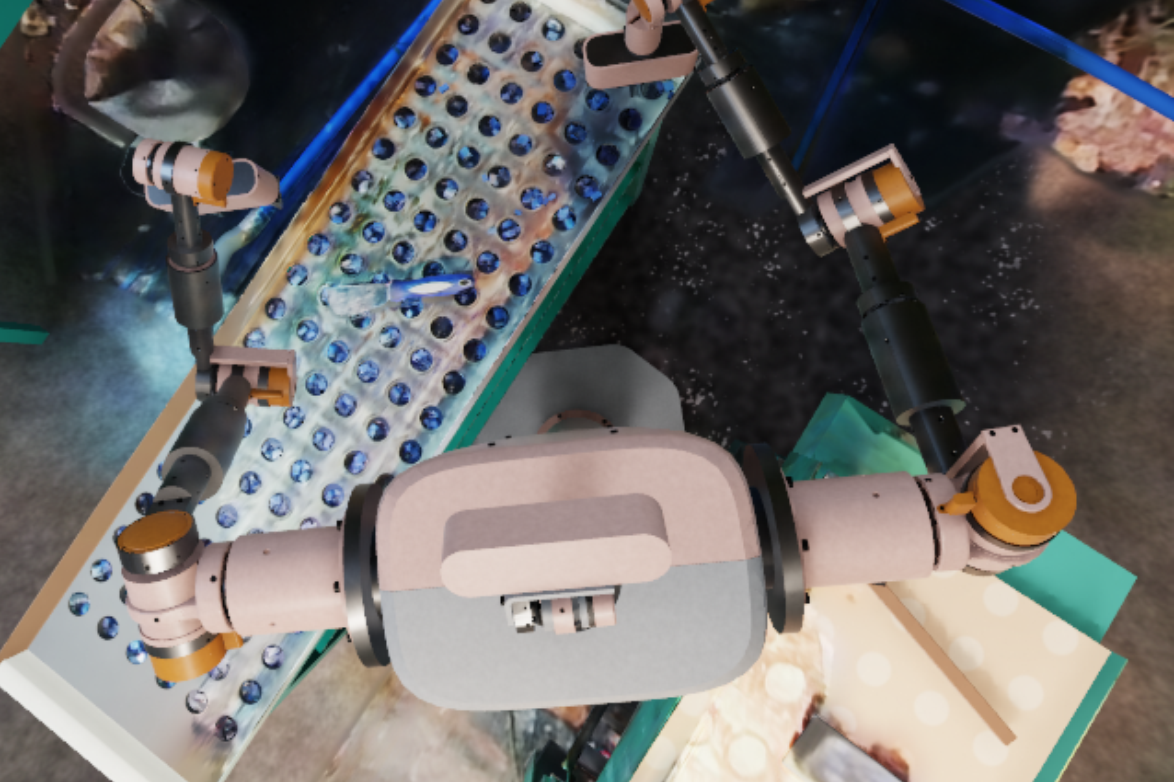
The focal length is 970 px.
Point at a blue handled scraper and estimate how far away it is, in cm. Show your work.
Location: (367, 297)
Opposite edges: (327, 302), (474, 285)
Size in the image = sqrt((474 - 327)^2 + (302 - 285)^2) = 148 px
Real size: about 21.9 cm
Depth = focal length * real size / size in the image = 970 * 21.9 / 148 = 143.5 cm
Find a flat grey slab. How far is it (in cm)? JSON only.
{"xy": [828, 755], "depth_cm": 122.8}
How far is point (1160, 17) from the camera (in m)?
2.134
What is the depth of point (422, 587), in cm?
81.1
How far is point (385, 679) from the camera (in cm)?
217.2
